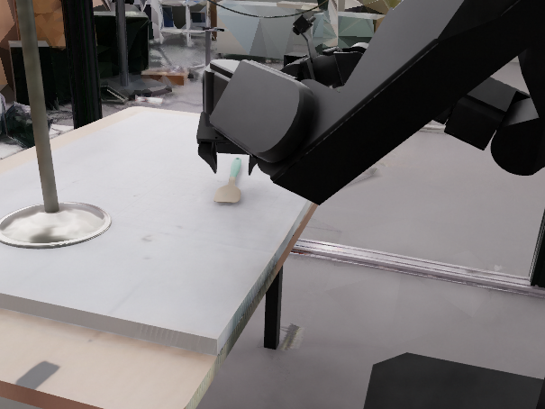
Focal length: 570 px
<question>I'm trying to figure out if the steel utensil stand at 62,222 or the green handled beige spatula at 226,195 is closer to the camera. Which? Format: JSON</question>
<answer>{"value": "steel utensil stand"}</answer>
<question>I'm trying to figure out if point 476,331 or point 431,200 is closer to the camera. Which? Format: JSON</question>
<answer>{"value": "point 476,331"}</answer>
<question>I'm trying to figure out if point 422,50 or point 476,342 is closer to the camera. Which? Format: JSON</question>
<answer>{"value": "point 422,50"}</answer>
